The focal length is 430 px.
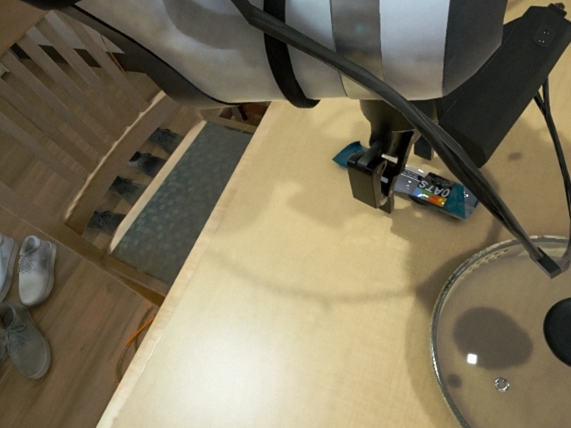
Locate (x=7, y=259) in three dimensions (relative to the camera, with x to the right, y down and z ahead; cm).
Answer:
(-100.7, 16.6, 159.9)

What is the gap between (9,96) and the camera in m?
0.782

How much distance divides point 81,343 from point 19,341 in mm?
184

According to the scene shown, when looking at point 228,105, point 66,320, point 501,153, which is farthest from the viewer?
point 66,320

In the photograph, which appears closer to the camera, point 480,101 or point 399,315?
point 480,101

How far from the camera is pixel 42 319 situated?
4.795 ft

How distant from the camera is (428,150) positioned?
45.7 cm

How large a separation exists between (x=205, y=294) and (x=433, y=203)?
264 millimetres

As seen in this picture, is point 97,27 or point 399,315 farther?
point 399,315

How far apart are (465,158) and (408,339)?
26.5 centimetres

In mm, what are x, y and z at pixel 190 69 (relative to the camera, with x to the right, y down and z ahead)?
(-44, -67, 201)

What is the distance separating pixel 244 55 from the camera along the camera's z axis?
190 millimetres

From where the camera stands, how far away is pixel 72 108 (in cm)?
204.0

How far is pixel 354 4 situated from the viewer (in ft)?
0.535

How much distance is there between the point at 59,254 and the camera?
1.593m

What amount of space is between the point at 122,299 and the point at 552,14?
4.597 ft

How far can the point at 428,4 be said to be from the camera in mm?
156

